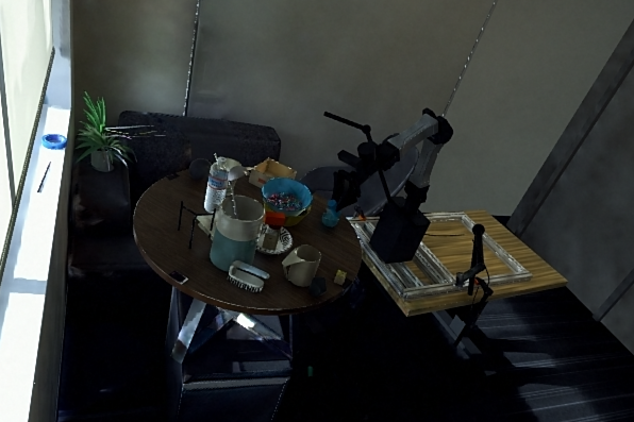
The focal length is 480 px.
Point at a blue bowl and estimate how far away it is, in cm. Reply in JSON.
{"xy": [273, 187], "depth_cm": 171.8}
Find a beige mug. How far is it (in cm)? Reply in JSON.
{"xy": [301, 256], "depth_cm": 146.7}
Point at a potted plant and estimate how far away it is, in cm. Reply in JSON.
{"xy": [104, 147], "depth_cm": 241.2}
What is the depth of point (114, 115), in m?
2.71
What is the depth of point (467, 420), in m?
2.50
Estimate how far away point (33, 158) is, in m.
1.95
